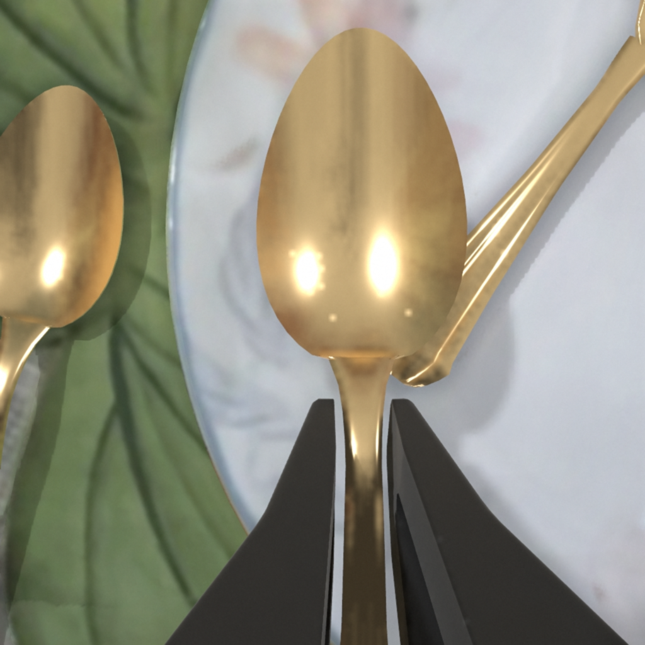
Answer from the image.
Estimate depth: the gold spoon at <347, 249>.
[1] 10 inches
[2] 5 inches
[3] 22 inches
2
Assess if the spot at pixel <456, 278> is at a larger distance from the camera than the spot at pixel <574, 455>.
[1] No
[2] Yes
1
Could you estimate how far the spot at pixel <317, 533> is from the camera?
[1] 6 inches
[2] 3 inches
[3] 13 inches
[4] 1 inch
2
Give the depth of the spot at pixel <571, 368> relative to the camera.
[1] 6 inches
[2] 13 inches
1
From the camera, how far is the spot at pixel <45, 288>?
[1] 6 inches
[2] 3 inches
1
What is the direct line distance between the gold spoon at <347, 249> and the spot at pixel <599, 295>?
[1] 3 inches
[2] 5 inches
1
